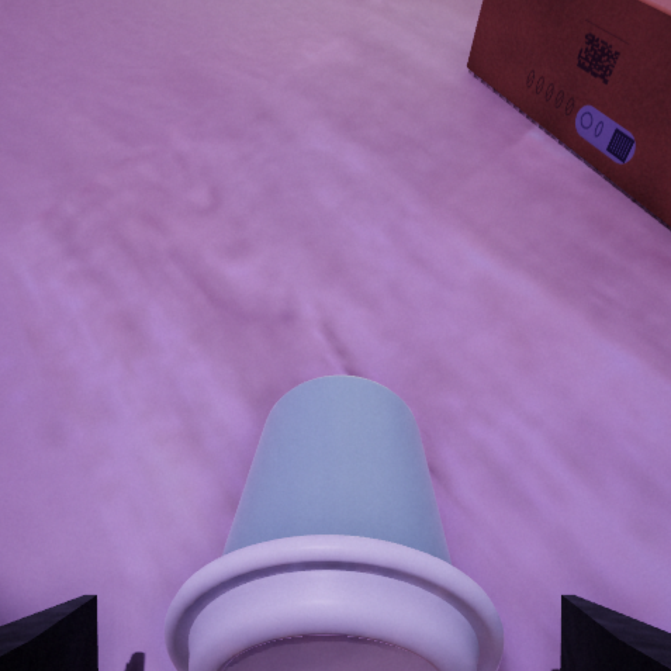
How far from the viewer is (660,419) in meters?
0.123

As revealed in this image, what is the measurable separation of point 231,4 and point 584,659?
0.284 m

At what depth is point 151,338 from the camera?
125 mm

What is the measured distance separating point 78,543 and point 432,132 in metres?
0.165

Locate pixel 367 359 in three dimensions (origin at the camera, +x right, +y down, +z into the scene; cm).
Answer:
(0.7, 0.5, 12.7)

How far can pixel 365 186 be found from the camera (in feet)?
0.572

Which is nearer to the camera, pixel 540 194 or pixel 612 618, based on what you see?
pixel 612 618

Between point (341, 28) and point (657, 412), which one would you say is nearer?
point (657, 412)

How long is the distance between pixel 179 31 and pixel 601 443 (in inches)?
8.75

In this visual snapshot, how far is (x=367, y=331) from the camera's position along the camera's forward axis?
13.3 cm

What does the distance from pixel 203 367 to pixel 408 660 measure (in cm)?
7.4

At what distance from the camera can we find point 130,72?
21.2 centimetres

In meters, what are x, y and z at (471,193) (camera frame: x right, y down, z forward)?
(0.040, -0.042, 0.177)

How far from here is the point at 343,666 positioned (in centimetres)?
6.1

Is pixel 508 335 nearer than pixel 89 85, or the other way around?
pixel 508 335

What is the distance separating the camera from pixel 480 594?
62 millimetres

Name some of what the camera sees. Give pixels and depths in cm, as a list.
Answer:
- small container (332, 557): 5.7 cm

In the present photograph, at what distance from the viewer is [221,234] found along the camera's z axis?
0.499ft
